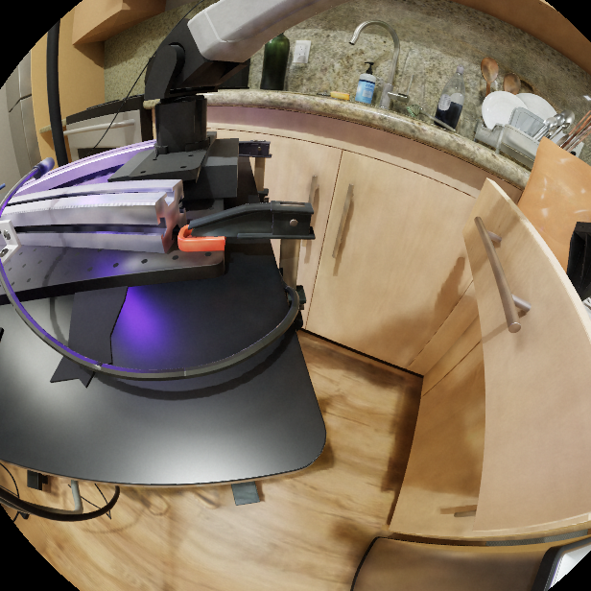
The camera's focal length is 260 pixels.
### distance the blue soap bottle at x=367, y=93 and the point at x=447, y=413
Answer in m.
1.099

### How far away from the viewer does the point at x=447, y=413 sit, in m?
0.543

### How far does the camera sit from the grey dish rack at x=528, y=148, in m?
0.382

